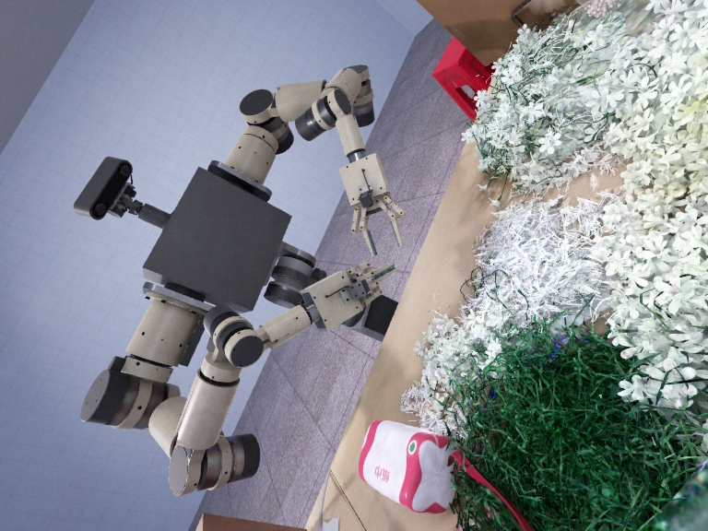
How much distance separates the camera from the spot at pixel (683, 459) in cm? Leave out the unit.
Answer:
29.5
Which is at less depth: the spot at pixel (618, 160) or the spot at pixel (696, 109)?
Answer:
spot at pixel (696, 109)
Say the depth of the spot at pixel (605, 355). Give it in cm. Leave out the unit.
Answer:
39.7
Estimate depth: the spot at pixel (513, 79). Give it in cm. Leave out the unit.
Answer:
60.6
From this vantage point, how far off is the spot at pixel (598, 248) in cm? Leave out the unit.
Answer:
45.3
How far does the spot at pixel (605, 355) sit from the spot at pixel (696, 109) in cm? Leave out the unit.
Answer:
29.7
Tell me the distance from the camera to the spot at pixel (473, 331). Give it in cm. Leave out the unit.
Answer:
56.1
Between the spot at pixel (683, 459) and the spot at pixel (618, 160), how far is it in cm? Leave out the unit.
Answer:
38.9
